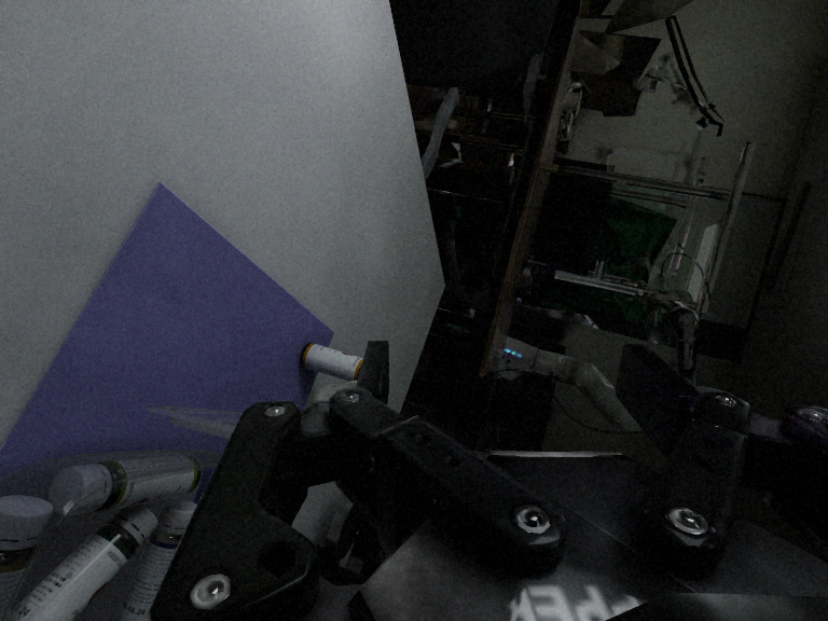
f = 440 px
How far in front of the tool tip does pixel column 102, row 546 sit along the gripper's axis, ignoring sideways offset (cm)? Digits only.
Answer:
0.9
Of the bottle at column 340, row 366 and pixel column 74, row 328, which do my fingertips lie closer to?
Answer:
pixel column 74, row 328
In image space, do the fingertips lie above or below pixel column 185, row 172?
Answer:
Below
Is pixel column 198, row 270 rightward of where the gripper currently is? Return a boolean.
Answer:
False
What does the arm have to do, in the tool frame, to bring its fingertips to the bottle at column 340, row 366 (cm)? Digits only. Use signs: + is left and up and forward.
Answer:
[9.8, -10.4, 19.1]
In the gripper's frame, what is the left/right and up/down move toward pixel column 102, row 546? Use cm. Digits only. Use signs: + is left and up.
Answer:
[18.9, -11.2]
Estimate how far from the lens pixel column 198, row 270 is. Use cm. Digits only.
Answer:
26.0
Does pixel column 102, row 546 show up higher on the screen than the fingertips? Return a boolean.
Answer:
False
